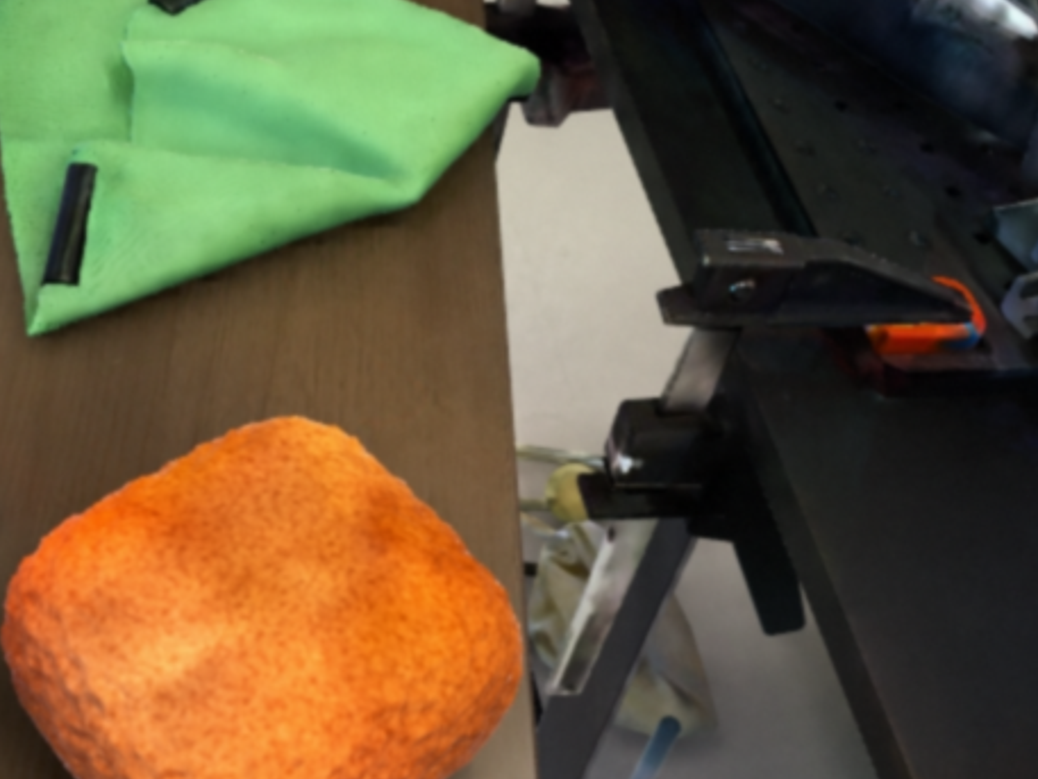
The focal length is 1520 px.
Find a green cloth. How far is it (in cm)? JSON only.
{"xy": [178, 162], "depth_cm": 50.7}
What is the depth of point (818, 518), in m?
0.460
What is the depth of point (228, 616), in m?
0.341
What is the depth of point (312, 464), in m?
0.369
